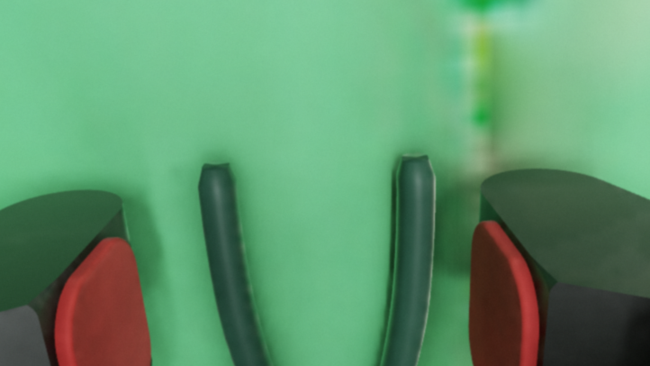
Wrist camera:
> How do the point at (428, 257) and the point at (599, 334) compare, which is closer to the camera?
point at (599, 334)
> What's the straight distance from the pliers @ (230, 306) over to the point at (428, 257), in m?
0.049
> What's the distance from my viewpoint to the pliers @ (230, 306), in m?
0.144
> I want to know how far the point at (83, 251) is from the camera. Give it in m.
0.100
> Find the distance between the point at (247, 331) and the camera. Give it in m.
0.147
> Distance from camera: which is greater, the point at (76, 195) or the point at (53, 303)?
point at (76, 195)
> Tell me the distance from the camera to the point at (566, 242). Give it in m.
0.094
